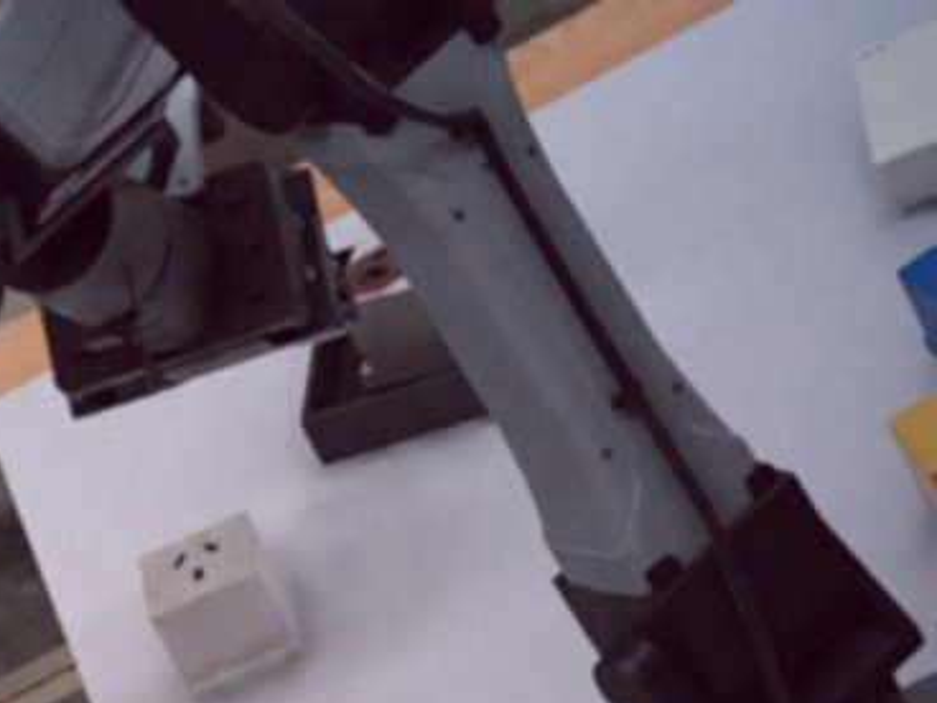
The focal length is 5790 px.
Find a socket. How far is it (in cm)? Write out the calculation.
Pixel: (225, 638)
Opposite edges: (189, 535), (254, 680)
Apparent size = sqrt((254 - 189)^2 + (680 - 535)^2) = 159 px
True size ≈ 6.4 cm
Depth = focal length * true size / apparent size = 5790 * 6.4 / 159 = 233.1 cm
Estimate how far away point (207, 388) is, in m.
2.433
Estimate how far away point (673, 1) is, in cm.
254.5
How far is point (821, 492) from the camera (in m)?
2.173
